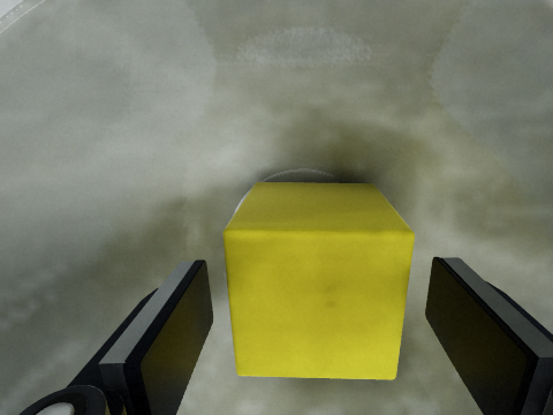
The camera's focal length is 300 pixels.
how far away is the yellow cube at (313, 279) from the camera in this shot
Roughly is fine. Write numbers in words. eight centimetres
What's the camera's distance to the surface at (27, 204)? Roughly is fine. Write numbers in words. seven centimetres
How far does the surface at (176, 408) lie from the point of view of this shot? Roughly is fine. Write numbers in words. six centimetres
Guess how far the surface at (95, 135) is from the lens. Roughly is fine. Write numbers in words. seven centimetres
the surface at (201, 272) further than 6 centimetres from cam
Yes or no? yes
The surface at (530, 140) — depth? Roughly is fine. Write numbers in words. six centimetres
